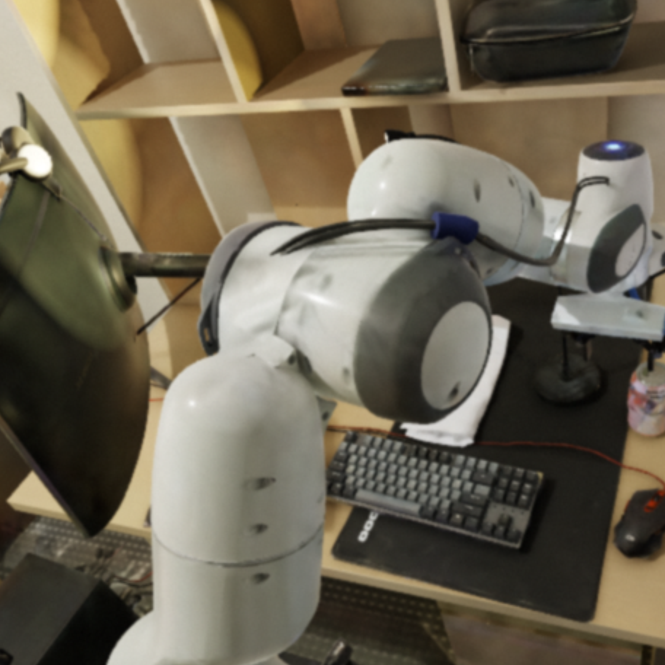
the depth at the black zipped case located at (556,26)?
Approx. 928mm.
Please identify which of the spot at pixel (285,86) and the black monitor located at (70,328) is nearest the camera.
The black monitor located at (70,328).
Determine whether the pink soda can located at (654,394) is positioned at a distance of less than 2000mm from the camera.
Yes.
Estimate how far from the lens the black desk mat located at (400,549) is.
Approx. 1015mm.
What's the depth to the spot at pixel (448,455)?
Approx. 1077mm.
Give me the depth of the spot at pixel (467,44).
Approx. 1000mm.
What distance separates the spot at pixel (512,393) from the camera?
Approx. 1188mm.
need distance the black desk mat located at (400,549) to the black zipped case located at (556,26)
Approx. 798mm.
